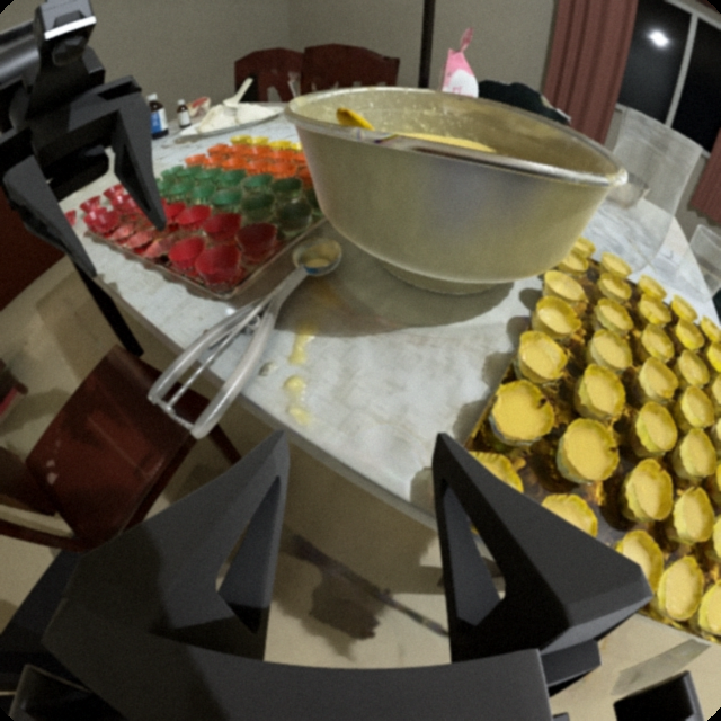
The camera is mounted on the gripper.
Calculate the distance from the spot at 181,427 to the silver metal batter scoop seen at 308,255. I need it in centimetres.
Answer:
50.4 centimeters
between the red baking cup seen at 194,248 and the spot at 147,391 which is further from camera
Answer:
the spot at 147,391
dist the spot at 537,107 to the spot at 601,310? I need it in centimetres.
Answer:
80.6 centimeters
